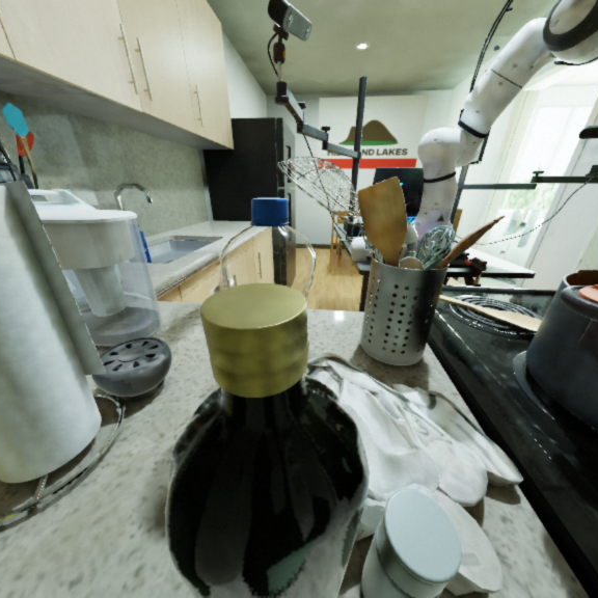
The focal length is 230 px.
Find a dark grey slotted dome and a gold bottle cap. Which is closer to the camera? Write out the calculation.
Dark grey slotted dome: at (130, 364), depth ≈ 32.4 cm
Gold bottle cap: at (267, 325), depth ≈ 5.9 cm
Depths: 5.9 < 32.4
Answer: gold bottle cap
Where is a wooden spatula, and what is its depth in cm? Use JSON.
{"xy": [389, 239], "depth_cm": 35.1}
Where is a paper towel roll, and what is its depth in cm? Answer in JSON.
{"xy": [9, 279], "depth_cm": 18.9}
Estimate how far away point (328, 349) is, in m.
0.455
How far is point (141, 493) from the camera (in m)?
0.238
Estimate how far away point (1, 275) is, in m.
0.184
